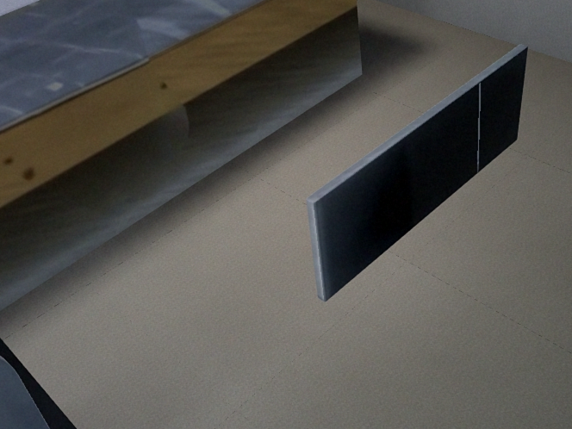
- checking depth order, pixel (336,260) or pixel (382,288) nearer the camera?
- pixel (336,260)
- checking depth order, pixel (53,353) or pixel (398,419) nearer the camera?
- pixel (398,419)
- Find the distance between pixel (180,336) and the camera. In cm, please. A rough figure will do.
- 177 centimeters
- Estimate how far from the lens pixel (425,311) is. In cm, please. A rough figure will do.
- 174 centimeters
